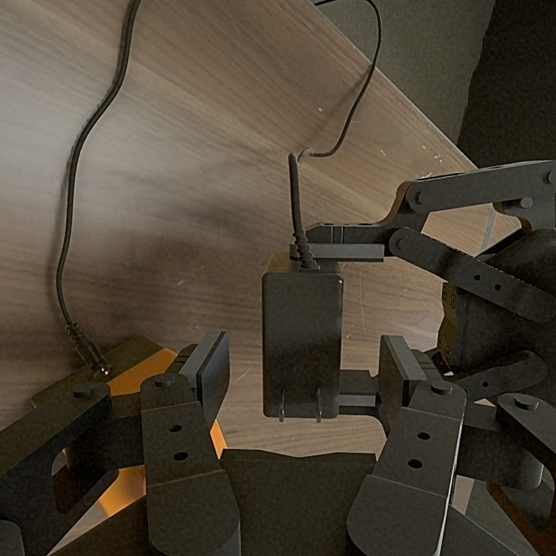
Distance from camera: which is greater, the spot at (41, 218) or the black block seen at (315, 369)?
The spot at (41, 218)
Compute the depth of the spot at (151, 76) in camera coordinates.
260 millimeters
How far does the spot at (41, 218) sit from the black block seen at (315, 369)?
170 millimeters
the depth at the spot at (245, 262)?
329 millimeters
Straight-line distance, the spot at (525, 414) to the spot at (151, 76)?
256 millimeters
